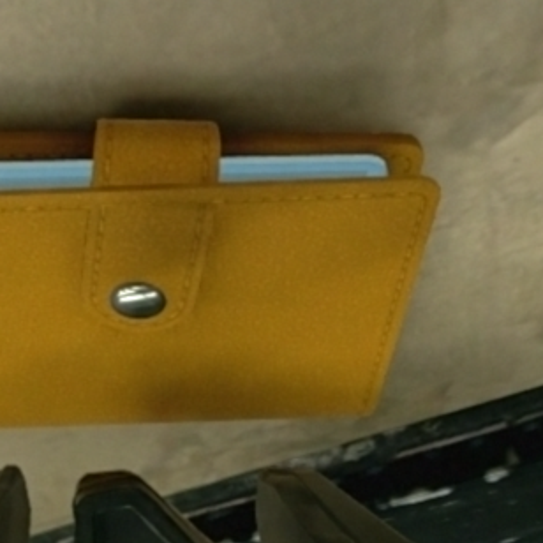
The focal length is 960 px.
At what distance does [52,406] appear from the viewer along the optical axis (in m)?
0.21

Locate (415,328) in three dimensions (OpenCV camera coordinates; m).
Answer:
(0.034, 0.013, 0.241)

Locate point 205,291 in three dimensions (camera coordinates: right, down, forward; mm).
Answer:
(-13, 4, 180)

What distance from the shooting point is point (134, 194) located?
15.7cm

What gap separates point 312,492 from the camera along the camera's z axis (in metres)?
0.13

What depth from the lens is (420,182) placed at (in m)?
0.16

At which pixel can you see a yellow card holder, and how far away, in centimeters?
[226, 252], 17.2 centimeters

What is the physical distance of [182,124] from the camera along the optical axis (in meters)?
0.17

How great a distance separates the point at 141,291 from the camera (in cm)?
17.1

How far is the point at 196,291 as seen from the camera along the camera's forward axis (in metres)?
0.17

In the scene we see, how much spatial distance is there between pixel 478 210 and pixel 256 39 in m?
0.07

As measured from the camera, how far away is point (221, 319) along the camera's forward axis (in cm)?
18.8
